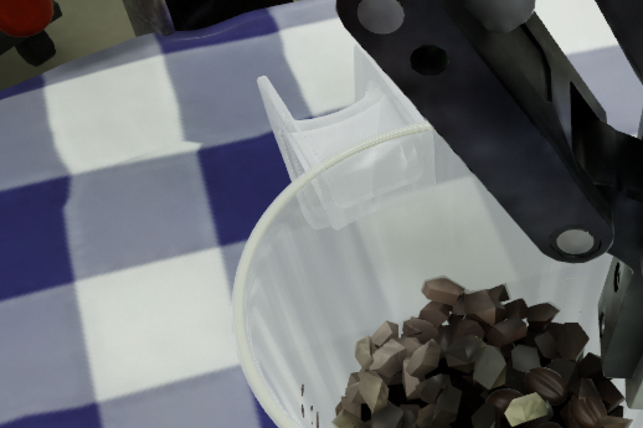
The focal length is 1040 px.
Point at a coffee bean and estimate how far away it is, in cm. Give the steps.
Location: (543, 382)
Opposite edges: (526, 373), (567, 396)
Span in pixels = sqrt((567 - 526)^2 + (396 - 373)^2) = 47 px
Physical span ≈ 1.0 cm
Depth = focal length * physical span / span in pixels = 1040 * 1.0 / 47 = 22.1 cm
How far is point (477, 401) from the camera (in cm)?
23.7
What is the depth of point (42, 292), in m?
0.299
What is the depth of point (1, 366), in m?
0.285
